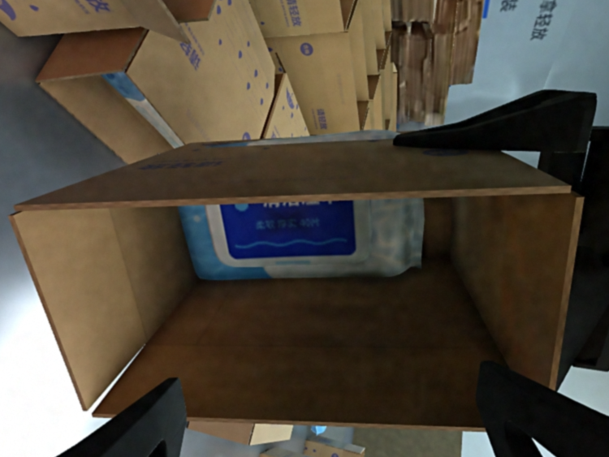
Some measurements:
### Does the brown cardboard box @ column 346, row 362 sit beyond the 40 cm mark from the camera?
Nope.

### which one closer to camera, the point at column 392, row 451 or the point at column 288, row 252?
The point at column 288, row 252.

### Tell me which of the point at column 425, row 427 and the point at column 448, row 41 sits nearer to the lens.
The point at column 425, row 427.

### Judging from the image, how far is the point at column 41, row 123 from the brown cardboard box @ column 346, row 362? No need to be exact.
28 cm.

